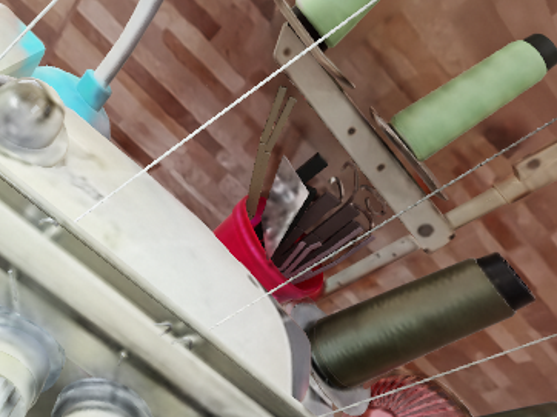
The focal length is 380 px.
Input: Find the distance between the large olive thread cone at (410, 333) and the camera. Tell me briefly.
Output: The distance from the camera to the large olive thread cone at (410, 333) is 35.6 cm.
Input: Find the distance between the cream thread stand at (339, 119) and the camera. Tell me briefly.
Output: The distance from the camera to the cream thread stand at (339, 119) is 38.0 cm.
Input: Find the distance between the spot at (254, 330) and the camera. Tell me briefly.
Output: The distance from the camera to the spot at (254, 330) is 14.5 cm.
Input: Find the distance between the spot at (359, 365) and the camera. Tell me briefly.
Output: The distance from the camera to the spot at (359, 365) is 36.8 cm.
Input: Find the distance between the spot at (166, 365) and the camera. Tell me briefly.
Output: The distance from the camera to the spot at (166, 365) is 9.2 cm.
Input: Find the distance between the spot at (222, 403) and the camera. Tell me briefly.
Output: The distance from the camera to the spot at (222, 403) is 9.9 cm.
